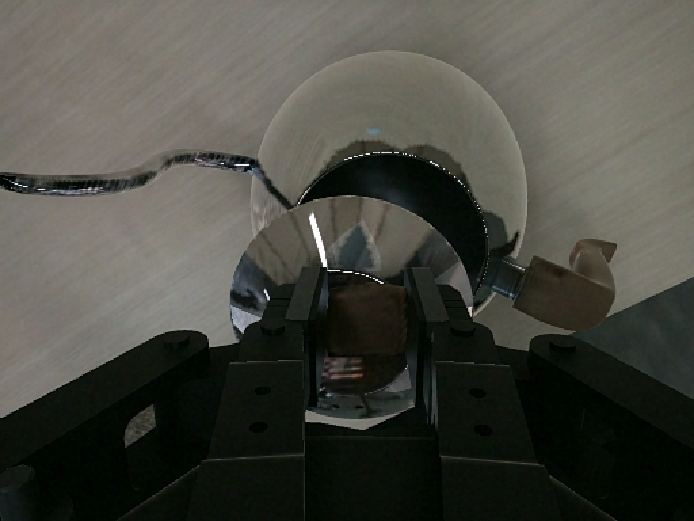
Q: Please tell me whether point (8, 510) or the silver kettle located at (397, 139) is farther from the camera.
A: silver kettle located at (397, 139)
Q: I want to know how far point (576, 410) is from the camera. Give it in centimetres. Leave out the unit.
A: 10.5
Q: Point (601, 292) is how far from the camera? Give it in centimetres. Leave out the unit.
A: 22.6
